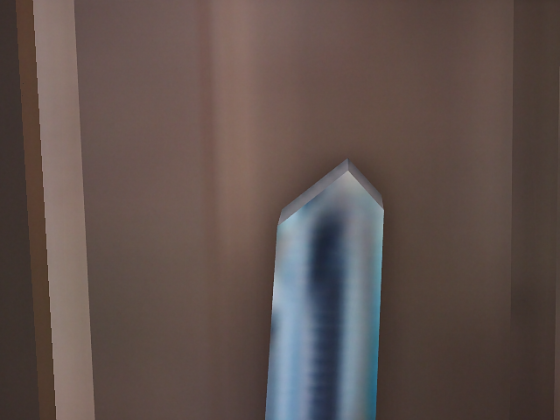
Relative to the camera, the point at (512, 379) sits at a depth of 0.184 m.
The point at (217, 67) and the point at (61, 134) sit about 0.045 m from each other.
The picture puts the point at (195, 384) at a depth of 0.184 m.
